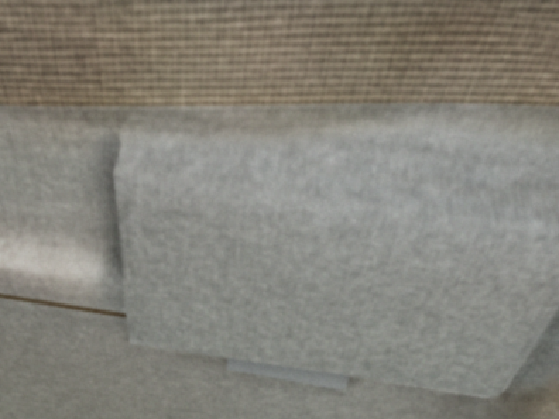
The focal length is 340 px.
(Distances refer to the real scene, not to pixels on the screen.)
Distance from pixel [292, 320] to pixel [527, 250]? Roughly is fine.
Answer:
9 centimetres
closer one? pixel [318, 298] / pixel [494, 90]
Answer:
pixel [494, 90]
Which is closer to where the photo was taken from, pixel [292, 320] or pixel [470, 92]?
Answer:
pixel [470, 92]
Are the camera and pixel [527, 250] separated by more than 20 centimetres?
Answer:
no
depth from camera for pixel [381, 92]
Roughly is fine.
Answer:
11 centimetres
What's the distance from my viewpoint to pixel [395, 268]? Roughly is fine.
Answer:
13 centimetres
